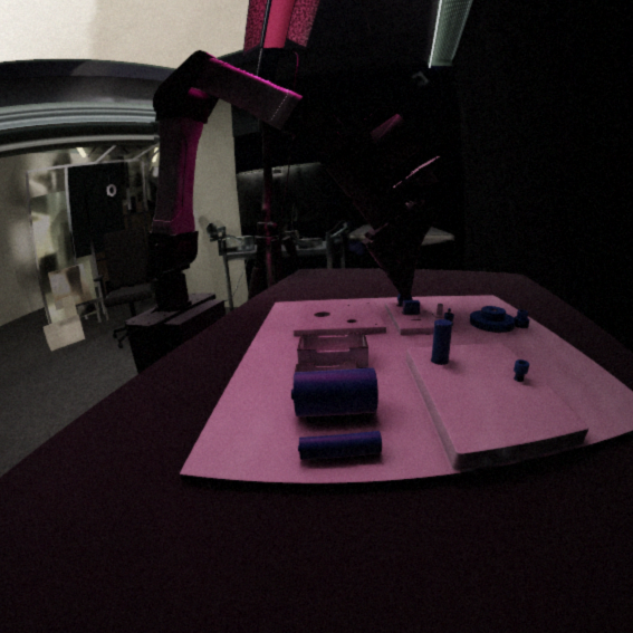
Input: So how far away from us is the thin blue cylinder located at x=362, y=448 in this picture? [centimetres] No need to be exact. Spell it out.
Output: eighteen centimetres
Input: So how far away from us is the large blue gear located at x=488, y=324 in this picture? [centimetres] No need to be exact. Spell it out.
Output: thirty-six centimetres
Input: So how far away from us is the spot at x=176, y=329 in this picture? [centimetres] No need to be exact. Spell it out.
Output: forty-eight centimetres
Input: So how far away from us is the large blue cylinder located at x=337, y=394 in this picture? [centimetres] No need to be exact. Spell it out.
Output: twenty-one centimetres
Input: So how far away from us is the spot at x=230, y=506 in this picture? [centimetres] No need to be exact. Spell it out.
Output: fifteen centimetres
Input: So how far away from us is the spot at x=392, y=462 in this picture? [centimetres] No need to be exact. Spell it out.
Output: eighteen centimetres
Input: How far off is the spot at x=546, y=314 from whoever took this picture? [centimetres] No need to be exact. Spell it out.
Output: forty-two centimetres
